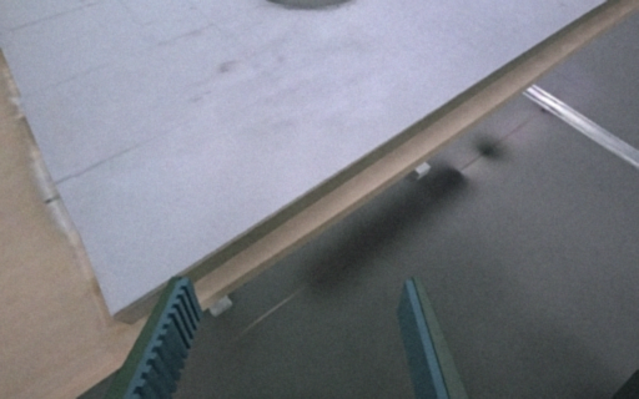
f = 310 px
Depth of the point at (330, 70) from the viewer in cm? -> roughly 31.1 cm
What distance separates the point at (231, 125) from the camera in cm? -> roughly 27.1 cm
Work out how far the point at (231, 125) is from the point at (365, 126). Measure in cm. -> roughly 11.8 cm
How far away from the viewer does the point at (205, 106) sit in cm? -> roughly 28.4 cm
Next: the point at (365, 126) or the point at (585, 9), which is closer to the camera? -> the point at (365, 126)
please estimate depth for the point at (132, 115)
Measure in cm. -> roughly 27.8 cm
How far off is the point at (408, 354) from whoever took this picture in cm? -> roughly 11.6 cm
